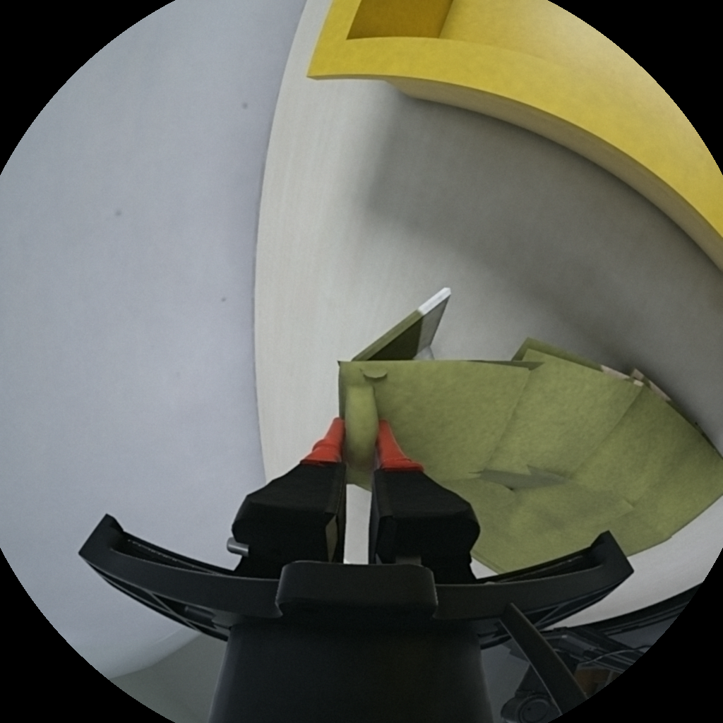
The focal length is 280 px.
Seen from the camera, of pixel 352,489 and pixel 90,275 the further one is pixel 352,489.
From the camera's viewpoint, the closer of pixel 541,523 and pixel 426,491 is pixel 426,491.
The distance between the lens and pixel 323,252 is 24.3 cm.
The scene depth at pixel 609,498 is 13.0 cm.
From pixel 327,174 to pixel 426,491 it is 24.1 cm.
Pixel 327,174 has a depth from the camera of 20.3 cm.
